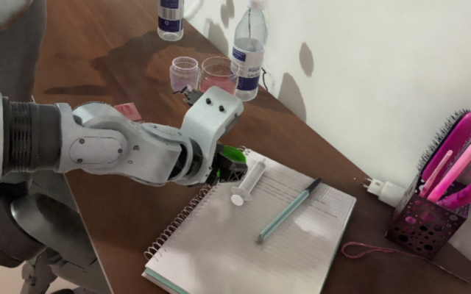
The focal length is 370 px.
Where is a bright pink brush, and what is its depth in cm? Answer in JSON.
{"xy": [458, 161], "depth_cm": 43.4}
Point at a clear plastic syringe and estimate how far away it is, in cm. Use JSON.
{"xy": [252, 177], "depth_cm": 57.5}
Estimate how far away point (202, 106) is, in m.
0.433
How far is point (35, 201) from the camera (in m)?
0.607
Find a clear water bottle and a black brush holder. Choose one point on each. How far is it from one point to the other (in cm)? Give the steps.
Clear water bottle: at (250, 45), depth ≈ 71.3 cm
Black brush holder: at (423, 241), depth ≈ 53.6 cm
Gap in the image plane ≈ 41.1 cm
Depth gap = 71.3 - 53.6 = 17.7 cm
Total distance = √(gap in the image plane² + depth gap²) = √(41.1² + 17.7²) = 44.7 cm
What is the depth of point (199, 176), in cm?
42.2
